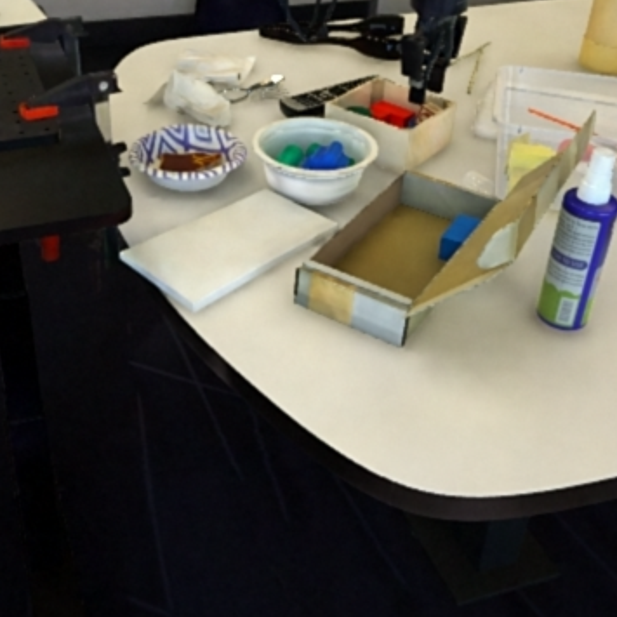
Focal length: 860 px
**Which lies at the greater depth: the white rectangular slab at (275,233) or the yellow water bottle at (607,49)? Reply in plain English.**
From the camera's viewpoint, the farther of the white rectangular slab at (275,233) and the yellow water bottle at (607,49) is the yellow water bottle.

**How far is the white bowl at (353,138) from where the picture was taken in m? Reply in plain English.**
The depth at the white bowl at (353,138) is 1.10 m.

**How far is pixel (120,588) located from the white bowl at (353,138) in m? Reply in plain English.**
The estimated distance from the white bowl at (353,138) to pixel (120,588) is 0.87 m.

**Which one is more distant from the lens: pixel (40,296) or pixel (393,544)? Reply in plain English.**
Between pixel (40,296) and pixel (393,544), the one lying at greater depth is pixel (40,296).

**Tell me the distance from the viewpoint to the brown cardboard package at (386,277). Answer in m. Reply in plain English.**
The brown cardboard package at (386,277) lies at roughly 0.94 m from the camera.

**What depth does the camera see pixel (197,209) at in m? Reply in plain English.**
The depth of pixel (197,209) is 1.03 m.

